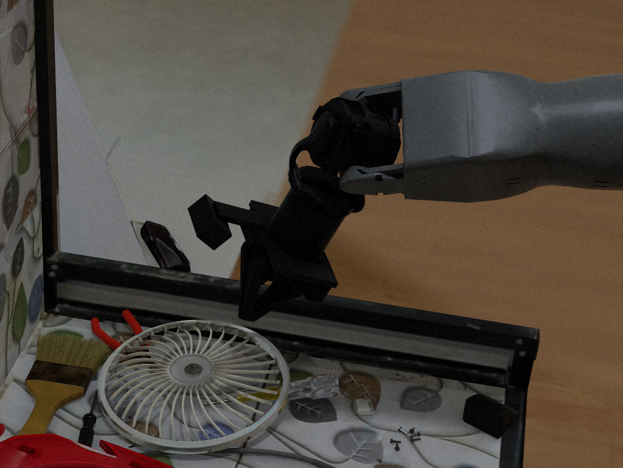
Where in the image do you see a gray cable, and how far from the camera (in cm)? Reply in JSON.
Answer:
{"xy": [233, 450], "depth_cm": 131.9}

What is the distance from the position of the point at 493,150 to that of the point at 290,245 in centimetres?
21.2

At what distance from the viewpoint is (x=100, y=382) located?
4.507 ft

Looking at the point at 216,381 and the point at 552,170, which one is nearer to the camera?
the point at 552,170

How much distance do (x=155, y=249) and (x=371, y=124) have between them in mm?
1655

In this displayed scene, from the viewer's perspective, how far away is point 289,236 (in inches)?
49.31

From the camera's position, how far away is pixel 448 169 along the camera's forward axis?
1.18m

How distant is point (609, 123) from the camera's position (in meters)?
1.16

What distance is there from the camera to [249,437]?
1.32m

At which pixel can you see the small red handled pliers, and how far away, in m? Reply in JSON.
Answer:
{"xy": [97, 329], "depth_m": 1.454}

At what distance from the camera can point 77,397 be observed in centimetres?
136.6

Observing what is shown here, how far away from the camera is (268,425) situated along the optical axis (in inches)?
52.55

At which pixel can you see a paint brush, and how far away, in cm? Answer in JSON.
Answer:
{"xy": [64, 356], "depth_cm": 140.6}

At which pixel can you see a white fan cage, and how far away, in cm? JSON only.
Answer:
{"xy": [177, 373], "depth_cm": 136.6}

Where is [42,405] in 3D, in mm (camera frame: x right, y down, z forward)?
(-262, 167, 1341)

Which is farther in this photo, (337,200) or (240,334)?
(240,334)

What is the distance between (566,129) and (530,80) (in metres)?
0.06

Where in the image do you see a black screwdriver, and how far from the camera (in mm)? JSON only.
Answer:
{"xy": [88, 419], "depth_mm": 1329}

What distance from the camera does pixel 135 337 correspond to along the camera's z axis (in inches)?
56.30

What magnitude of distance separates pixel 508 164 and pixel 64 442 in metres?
0.45

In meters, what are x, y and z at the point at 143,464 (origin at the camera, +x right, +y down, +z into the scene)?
(-0.143, 0.196, 1.168)
